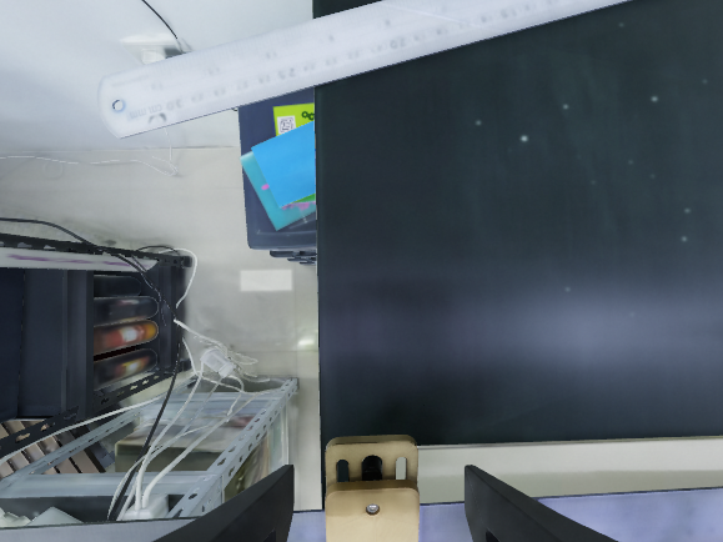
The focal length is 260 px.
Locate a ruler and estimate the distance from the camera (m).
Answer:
(350, 31), 0.115 m

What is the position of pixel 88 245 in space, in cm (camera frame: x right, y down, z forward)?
(-63.1, -5.6, 63.3)

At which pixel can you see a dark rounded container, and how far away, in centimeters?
[134, 305], 77.3 centimeters

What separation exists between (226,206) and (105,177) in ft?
1.49

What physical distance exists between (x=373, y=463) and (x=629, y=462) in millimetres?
107

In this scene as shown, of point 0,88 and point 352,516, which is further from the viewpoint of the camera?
point 0,88

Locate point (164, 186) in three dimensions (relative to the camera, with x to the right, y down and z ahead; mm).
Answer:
(-714, -303, 988)

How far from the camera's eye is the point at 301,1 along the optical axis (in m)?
0.48

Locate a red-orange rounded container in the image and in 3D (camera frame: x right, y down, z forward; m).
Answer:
[120,331], at (-0.651, 0.169, 0.733)

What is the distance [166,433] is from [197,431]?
6.5 cm

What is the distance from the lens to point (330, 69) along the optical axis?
0.376 ft

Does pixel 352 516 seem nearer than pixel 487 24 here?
Yes

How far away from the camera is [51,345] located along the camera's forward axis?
60.1 cm

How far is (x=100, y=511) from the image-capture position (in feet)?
1.45

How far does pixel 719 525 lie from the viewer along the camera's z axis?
9.4cm

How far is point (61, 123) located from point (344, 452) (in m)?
1.27

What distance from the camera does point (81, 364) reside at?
61.1cm

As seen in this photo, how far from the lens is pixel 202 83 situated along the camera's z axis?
11.7cm

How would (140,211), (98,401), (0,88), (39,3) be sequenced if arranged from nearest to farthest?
(39,3)
(98,401)
(0,88)
(140,211)

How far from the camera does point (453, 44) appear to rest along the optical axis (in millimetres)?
113
